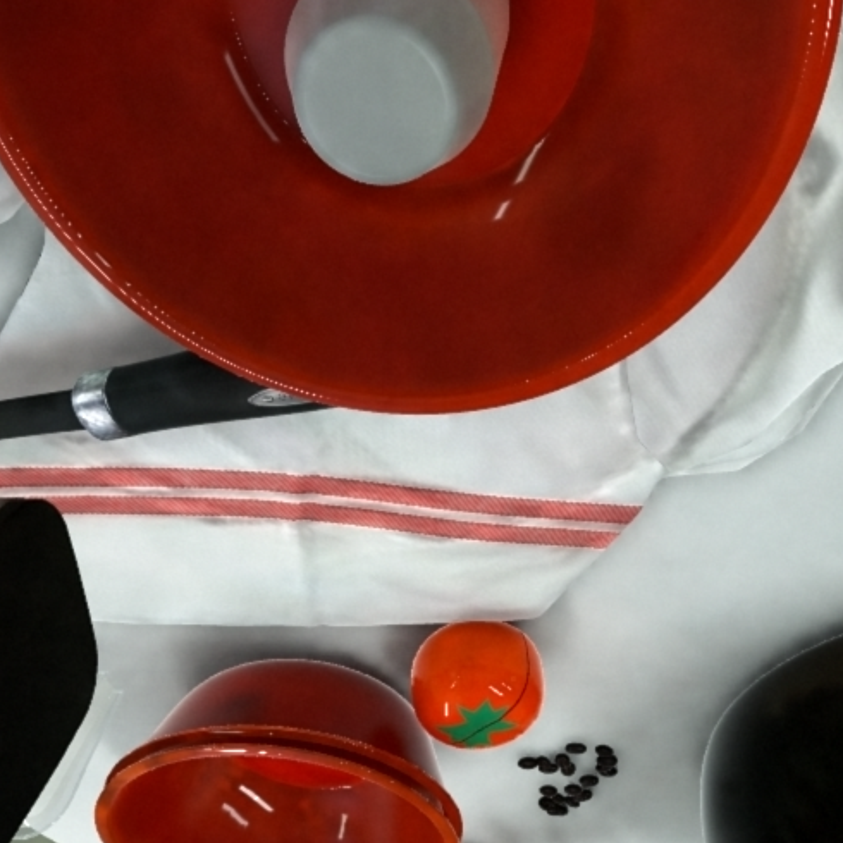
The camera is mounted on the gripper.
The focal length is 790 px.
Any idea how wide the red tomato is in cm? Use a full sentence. The red tomato measures 5.7 cm across.
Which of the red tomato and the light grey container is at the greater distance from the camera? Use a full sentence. Of the red tomato and the light grey container, the more distant from the viewpoint is the red tomato.
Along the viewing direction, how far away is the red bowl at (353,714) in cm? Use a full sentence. The camera sees the red bowl at (353,714) at a depth of 33.7 cm.
